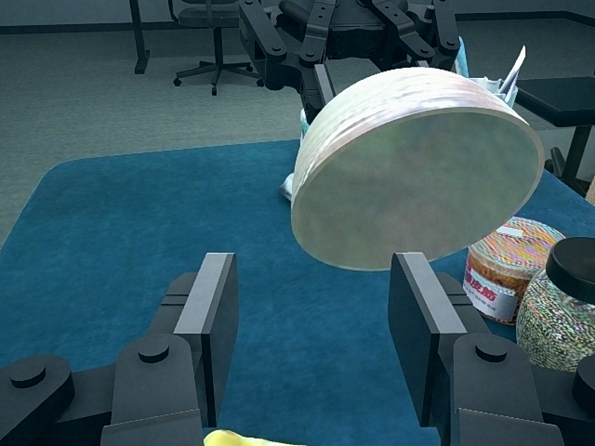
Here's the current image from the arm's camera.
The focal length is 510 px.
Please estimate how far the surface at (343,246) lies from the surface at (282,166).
Around 18.5 inches.
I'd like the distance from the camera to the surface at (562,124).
Its depth is about 72.0 inches.
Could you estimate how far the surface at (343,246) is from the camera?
The camera is 11.0 inches from the surface at (343,246).
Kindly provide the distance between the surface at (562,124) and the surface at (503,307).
About 64.5 inches apart.
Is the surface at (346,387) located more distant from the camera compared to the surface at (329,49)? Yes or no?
yes
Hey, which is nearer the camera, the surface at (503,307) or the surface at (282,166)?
The surface at (503,307) is closer.
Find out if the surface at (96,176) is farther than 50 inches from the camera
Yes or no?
no
